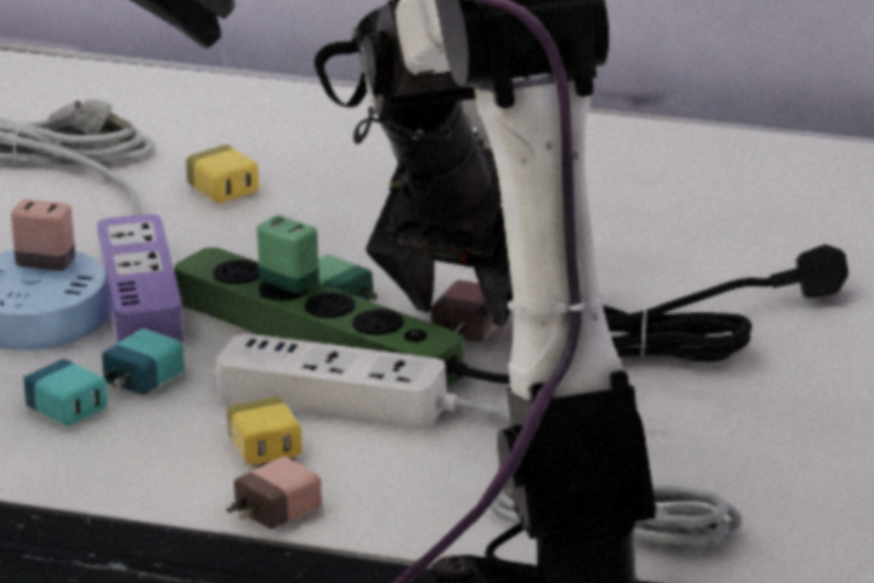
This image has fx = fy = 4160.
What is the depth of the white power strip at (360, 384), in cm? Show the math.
Real span ≈ 17.1 cm
Opposite edges: (216, 365), (457, 397)
Span in the image = √((457 - 216)² + (397 - 365)²) = 243 px
Distance from the camera = focal length · real span / span in the image = 4160 · 17.1 / 243 = 292.7 cm
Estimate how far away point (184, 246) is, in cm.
316.1
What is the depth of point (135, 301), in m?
3.015
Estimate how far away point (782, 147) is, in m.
3.270
